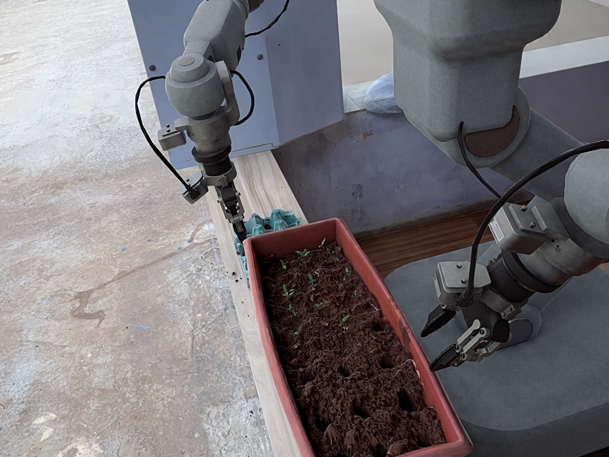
the terracotta planter near 367,272 distance from viewpoint - 91.7 cm
camera depth of the spot at 529,346 - 124.8 cm
the spot at 410,455/the spot at 200,72 farther from lens - The spot at 200,72
estimated 3D distance, the spot at 490,322 to the spot at 529,346 - 72.1 cm
est. distance the spot at 410,455 to the terracotta planter near 367,272 - 33.7 cm
